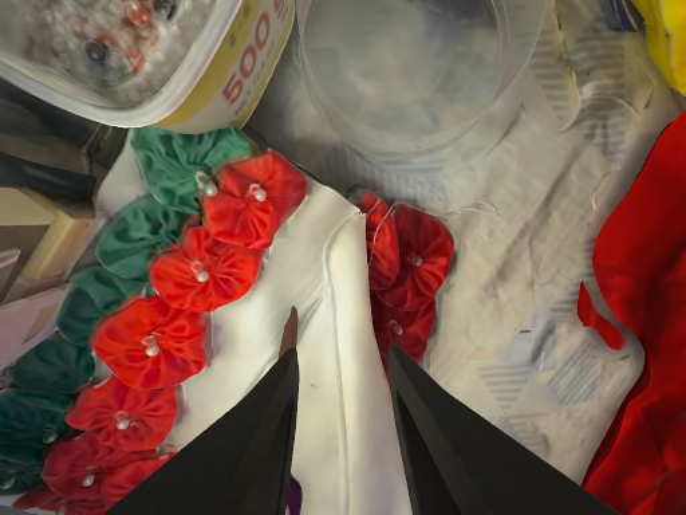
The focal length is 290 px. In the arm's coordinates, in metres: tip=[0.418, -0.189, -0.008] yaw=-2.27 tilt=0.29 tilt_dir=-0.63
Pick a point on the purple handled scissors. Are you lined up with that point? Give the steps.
Purple handled scissors: pixel (291, 333)
Where the gripper would land: (343, 300)
Error right in the picture ≈ -0.034 m
Error up in the picture ≈ -0.019 m
Picture right, in the arm's axes = (cos(yaw), sin(yaw)) = (cos(-2.27), sin(-2.27)) = (-0.644, -0.765)
Picture up, in the arm's axes = (-sin(yaw), cos(yaw)) = (0.765, -0.644)
Move = error right * picture right + error up * picture up = -0.034 * (-0.644, -0.765) + (-0.019) * (0.765, -0.644) = (0.007, 0.038) m
Goal = tip + move = (0.418, -0.189) + (0.007, 0.038) = (0.425, -0.151) m
Distance to move = sqrt(0.007^2 + 0.038^2) = 0.039 m
Lined up (within 0.02 m)? 0.039 >= 0.02, so no
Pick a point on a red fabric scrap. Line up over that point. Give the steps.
Red fabric scrap: pixel (583, 314)
Where the gripper would land: (343, 300)
Error right in the picture ≈ 0.173 m
Error up in the picture ≈ -0.023 m
Picture right, in the arm's axes = (cos(yaw), sin(yaw)) = (cos(-2.27), sin(-2.27)) = (-0.644, -0.765)
Picture up, in the arm's axes = (-sin(yaw), cos(yaw)) = (0.765, -0.644)
Move = error right * picture right + error up * picture up = 0.173 * (-0.644, -0.765) + (-0.023) * (0.765, -0.644) = (-0.129, -0.118) m
Goal = tip + move = (0.418, -0.189) + (-0.129, -0.118) = (0.289, -0.307) m
Distance to move = sqrt((-0.129)^2 + (-0.118)^2) = 0.175 m
Already lined up (within 0.02 m)? 0.175 >= 0.02, so no
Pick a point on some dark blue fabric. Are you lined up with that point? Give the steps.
Dark blue fabric: pixel (631, 16)
Where the gripper would land: (343, 300)
Error right in the picture ≈ 0.188 m
Error up in the picture ≈ 0.171 m
Picture right, in the arm's axes = (cos(yaw), sin(yaw)) = (cos(-2.27), sin(-2.27)) = (-0.644, -0.765)
Picture up, in the arm's axes = (-sin(yaw), cos(yaw)) = (0.765, -0.644)
Move = error right * picture right + error up * picture up = 0.188 * (-0.644, -0.765) + 0.171 * (0.765, -0.644) = (0.010, -0.254) m
Goal = tip + move = (0.418, -0.189) + (0.010, -0.254) = (0.428, -0.443) m
Distance to move = sqrt(0.010^2 + (-0.254)^2) = 0.254 m
Lined up (within 0.02 m)? 0.254 >= 0.02, so no
